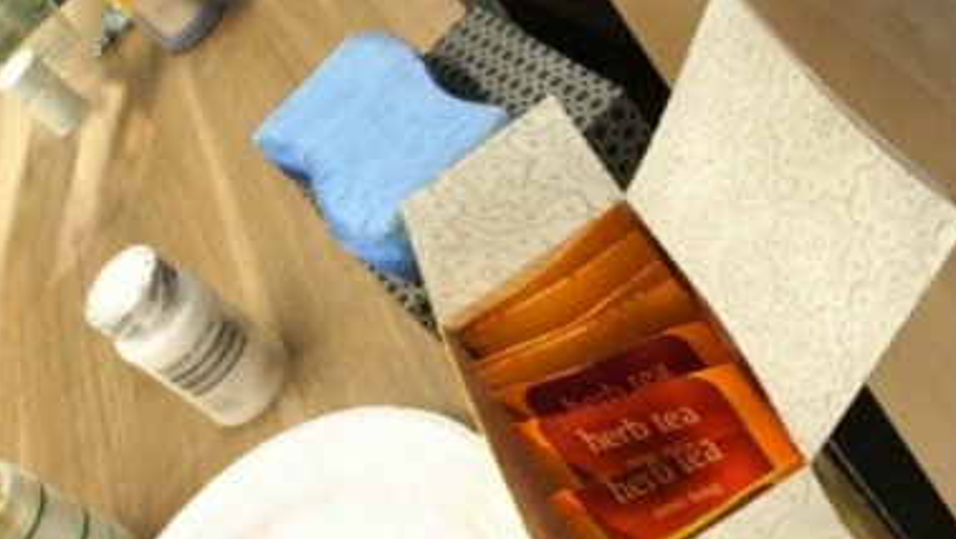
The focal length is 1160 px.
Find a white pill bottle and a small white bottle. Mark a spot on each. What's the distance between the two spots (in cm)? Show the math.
White pill bottle: at (201, 345), depth ≈ 48.2 cm
Small white bottle: at (29, 69), depth ≈ 77.1 cm
Gap in the image plane ≈ 23.8 cm
Depth gap = 77.1 - 48.2 = 28.9 cm
Total distance = √(gap in the image plane² + depth gap²) = √(23.8² + 28.9²) = 37.4 cm
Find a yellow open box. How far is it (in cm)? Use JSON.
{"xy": [797, 170], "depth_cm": 27.1}
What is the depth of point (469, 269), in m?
0.352
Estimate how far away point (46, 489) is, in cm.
47.7
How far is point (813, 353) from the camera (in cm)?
26.3
